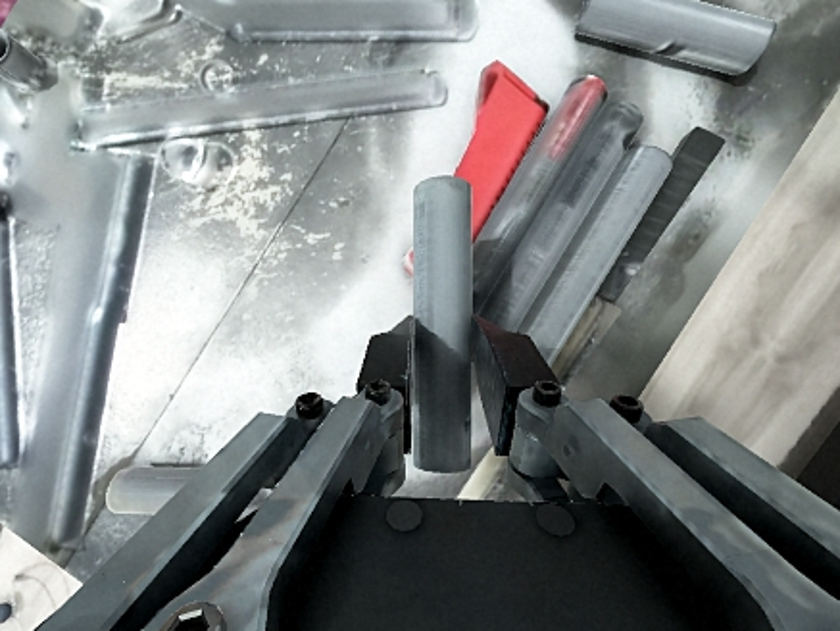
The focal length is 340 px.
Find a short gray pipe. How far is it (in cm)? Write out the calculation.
Location: (667, 20)
Opposite edges: (582, 2), (762, 50)
Size in pixels = √((762 − 582)² + (50 − 2)²) = 186 px
Actual size ≈ 9.3 cm
Depth = focal length × actual size / size in pixels = 340 × 9.3 / 186 = 17.0 cm
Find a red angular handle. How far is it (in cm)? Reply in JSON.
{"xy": [491, 166], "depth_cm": 17.7}
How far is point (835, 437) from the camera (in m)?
0.359
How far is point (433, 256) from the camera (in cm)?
11.8
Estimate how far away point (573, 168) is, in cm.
17.5
